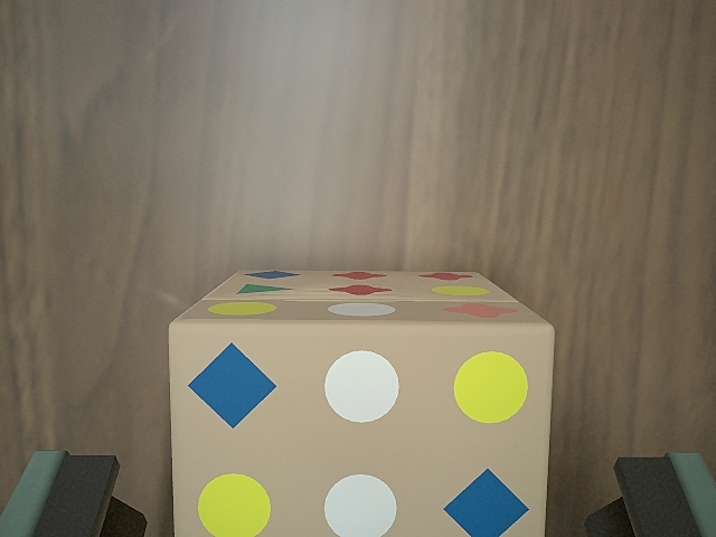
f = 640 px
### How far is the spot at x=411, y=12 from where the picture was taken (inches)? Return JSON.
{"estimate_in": 5.5}

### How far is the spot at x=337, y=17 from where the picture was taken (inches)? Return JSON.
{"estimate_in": 5.5}

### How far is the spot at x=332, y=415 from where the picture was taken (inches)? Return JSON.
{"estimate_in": 3.7}

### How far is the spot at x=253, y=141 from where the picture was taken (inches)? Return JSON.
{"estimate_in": 5.6}

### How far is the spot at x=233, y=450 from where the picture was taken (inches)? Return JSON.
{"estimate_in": 3.7}

